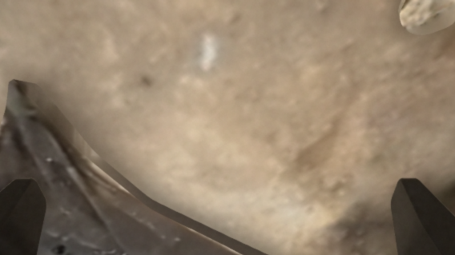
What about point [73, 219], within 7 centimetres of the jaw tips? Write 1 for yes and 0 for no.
0

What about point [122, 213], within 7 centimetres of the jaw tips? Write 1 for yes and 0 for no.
0

